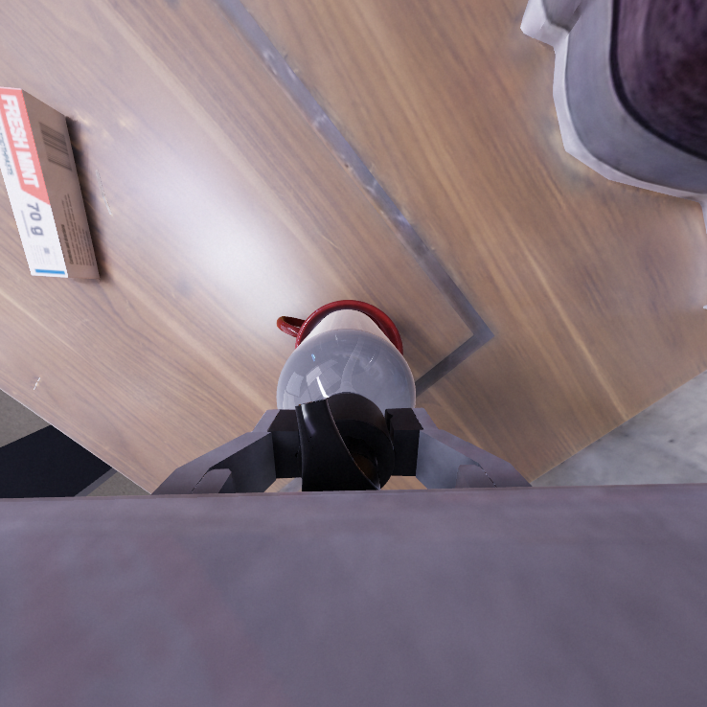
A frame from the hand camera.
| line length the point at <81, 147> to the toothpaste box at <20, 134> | 36 mm |
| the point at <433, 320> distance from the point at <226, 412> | 280 mm |
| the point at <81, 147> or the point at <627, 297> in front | The point at <81, 147> |
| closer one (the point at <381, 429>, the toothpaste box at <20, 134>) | The point at <381, 429> |
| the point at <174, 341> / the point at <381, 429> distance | 295 mm |
